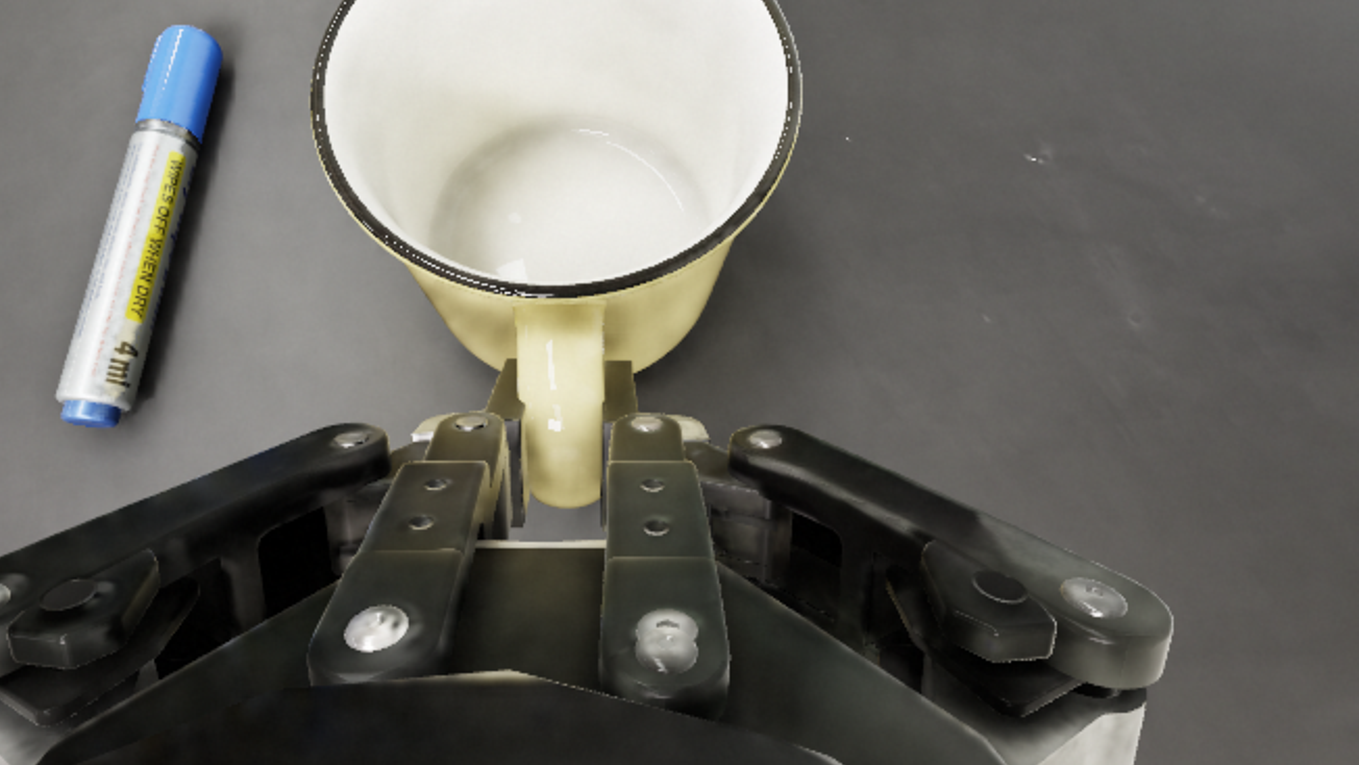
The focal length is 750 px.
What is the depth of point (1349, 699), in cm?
19.0
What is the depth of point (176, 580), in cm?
9.3
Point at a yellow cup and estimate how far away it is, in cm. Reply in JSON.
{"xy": [513, 169], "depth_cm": 22.8}
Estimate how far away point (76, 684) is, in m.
0.075
